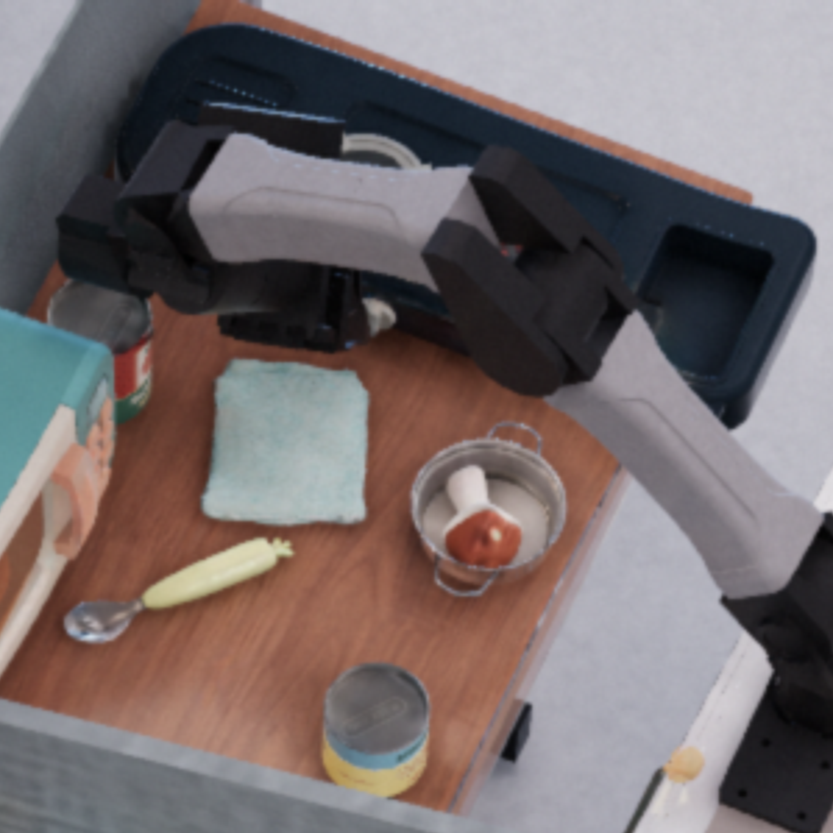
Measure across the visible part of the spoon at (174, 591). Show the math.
Physical span ≈ 15.2 cm
Edge pixels: (67, 632), (289, 549)
Apparent span = √((289 − 67)² + (632 − 549)²) = 237 px
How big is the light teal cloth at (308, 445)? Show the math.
Physical span ≈ 9.7 cm
Edge pixels: (215, 439), (367, 450)
Apparent span = √((367 − 215)² + (450 − 439)²) = 152 px
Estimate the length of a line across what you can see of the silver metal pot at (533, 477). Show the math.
Physical span ≈ 10.2 cm
Edge pixels: (421, 542), (559, 477)
Apparent span = √((559 − 421)² + (542 − 477)²) = 153 px
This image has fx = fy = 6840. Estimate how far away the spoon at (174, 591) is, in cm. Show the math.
Distance from the camera = focal length × physical span / apparent span = 6840 × 15.2 / 237 = 438.7 cm
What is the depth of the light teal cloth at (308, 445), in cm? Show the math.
Distance from the camera = focal length × physical span / apparent span = 6840 × 9.7 / 152 = 436.5 cm
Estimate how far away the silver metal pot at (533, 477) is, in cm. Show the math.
Distance from the camera = focal length × physical span / apparent span = 6840 × 10.2 / 153 = 456.0 cm
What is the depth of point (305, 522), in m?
4.363
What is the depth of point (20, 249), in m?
4.393
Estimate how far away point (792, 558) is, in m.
4.191
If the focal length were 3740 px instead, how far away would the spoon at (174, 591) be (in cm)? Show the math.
Distance from the camera = focal length × physical span / apparent span = 3740 × 15.2 / 237 = 239.9 cm
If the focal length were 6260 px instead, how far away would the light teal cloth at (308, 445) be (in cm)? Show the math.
Distance from the camera = focal length × physical span / apparent span = 6260 × 9.7 / 152 = 399.5 cm
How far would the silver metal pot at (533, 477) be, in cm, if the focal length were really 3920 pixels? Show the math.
Distance from the camera = focal length × physical span / apparent span = 3920 × 10.2 / 153 = 261.3 cm
